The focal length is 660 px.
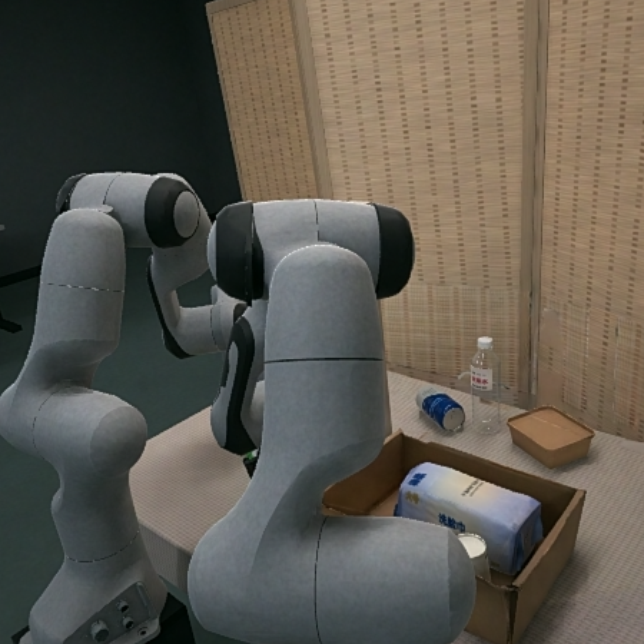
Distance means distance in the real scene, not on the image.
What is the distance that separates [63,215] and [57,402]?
0.250 meters

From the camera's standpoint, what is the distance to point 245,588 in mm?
547

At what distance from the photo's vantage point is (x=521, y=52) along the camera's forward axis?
1500 millimetres

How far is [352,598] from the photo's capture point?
528 millimetres

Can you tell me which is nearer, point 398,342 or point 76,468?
point 76,468

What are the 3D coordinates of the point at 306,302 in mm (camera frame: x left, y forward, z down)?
(13, 564, -17)

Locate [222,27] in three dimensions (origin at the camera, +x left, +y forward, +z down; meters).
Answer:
(0.298, 1.977, -0.883)

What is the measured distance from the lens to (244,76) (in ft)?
6.429

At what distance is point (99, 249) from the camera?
2.874ft

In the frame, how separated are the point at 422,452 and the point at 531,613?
0.352 meters

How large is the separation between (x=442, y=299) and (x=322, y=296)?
4.165ft

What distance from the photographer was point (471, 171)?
163.4 centimetres

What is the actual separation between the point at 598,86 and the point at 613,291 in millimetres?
438

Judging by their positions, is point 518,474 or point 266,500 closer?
point 266,500

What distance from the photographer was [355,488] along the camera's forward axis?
1.156 metres

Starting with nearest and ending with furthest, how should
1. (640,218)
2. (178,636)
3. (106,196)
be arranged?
(106,196), (178,636), (640,218)

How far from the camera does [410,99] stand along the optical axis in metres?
1.624
